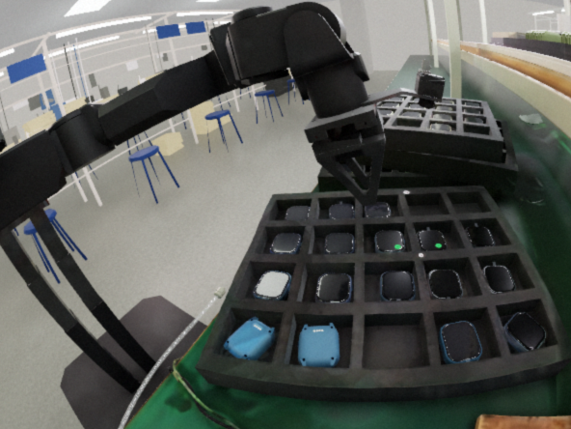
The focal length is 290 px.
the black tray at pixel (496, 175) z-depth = 14.5 in
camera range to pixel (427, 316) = 9.3 in
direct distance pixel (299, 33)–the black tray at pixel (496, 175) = 14.6 in
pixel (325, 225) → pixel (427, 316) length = 7.4 in
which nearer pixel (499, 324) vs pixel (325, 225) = Pixel (499, 324)
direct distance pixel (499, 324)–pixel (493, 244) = 5.1 in
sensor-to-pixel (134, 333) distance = 37.1 in
